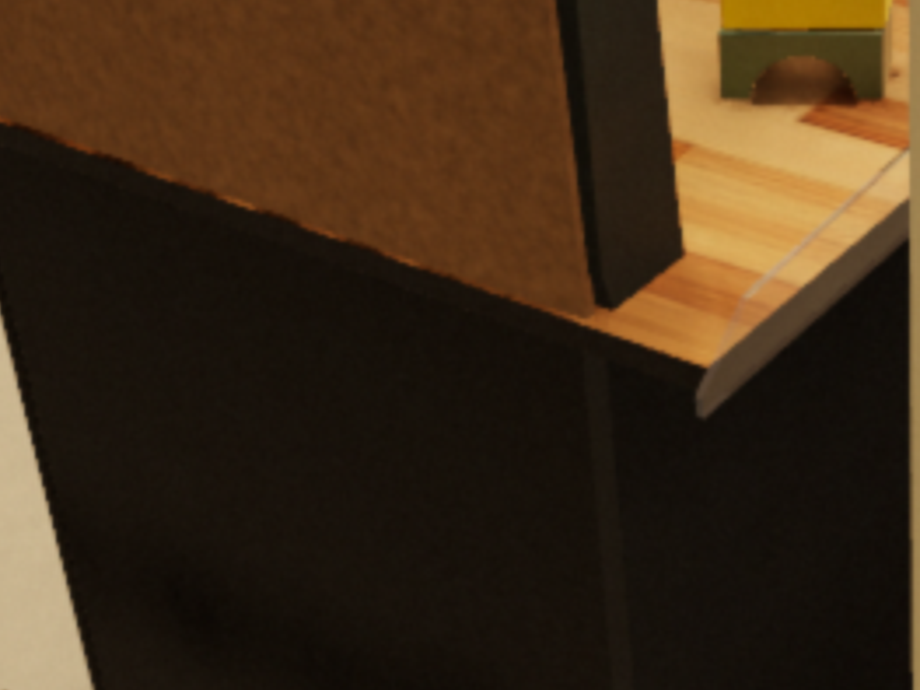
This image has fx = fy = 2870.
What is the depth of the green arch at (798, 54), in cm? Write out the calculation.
Physical size ≈ 6.4 cm
Edges: (717, 54), (892, 54)
Size in the image = 892 - 717 = 175 px
Depth = focal length * physical size / size in the image = 2870 * 6.4 / 175 = 105.0 cm
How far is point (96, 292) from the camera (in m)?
1.231
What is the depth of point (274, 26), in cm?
104.3
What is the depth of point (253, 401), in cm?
119.4
